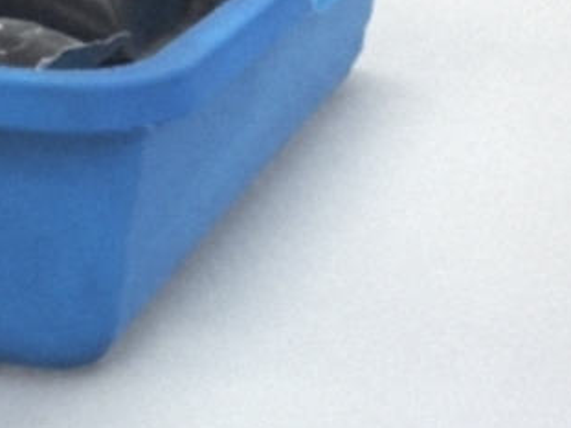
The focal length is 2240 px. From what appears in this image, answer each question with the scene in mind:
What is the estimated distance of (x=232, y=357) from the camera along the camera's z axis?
1.758ft

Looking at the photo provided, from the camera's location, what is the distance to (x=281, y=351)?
539 mm

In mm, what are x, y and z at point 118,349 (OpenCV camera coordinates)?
(-40, 33, 539)

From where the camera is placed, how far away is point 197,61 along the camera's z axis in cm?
49.2

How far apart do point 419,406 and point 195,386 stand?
0.053m

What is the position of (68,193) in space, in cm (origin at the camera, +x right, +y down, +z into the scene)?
(-4.8, -0.4, 49.7)

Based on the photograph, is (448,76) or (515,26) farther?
(515,26)

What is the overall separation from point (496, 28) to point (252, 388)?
0.339 m

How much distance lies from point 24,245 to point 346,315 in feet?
0.312

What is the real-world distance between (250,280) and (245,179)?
0.045 metres

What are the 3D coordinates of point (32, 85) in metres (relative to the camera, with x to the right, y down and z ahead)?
(-0.054, -0.027, 0.473)

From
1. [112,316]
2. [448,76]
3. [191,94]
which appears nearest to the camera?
[191,94]

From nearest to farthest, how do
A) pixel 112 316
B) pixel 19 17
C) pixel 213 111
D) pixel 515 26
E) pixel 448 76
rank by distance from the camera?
pixel 112 316 < pixel 213 111 < pixel 19 17 < pixel 448 76 < pixel 515 26

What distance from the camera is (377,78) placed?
764mm

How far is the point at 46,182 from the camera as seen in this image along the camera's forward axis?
49.6 cm

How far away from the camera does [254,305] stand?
22.32 inches

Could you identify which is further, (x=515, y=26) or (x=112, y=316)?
(x=515, y=26)

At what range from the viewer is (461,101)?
0.739m

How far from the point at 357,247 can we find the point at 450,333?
0.064 m

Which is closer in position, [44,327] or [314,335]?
[44,327]

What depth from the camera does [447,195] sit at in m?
0.649

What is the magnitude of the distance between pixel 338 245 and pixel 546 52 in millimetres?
215

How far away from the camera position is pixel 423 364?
53.3 cm
